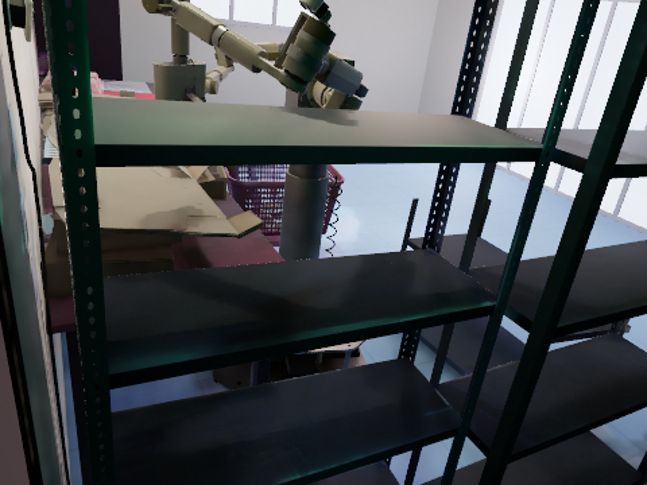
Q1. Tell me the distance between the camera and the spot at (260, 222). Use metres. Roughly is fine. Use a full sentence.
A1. The depth at the spot at (260, 222) is 1.3 m.

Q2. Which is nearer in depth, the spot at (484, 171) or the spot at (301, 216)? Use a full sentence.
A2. Of the spot at (301, 216) and the spot at (484, 171), the one nearer the lens is the spot at (484, 171).

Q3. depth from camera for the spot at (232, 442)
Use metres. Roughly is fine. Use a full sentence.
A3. The distance between the lens and the spot at (232, 442) is 1.2 m.

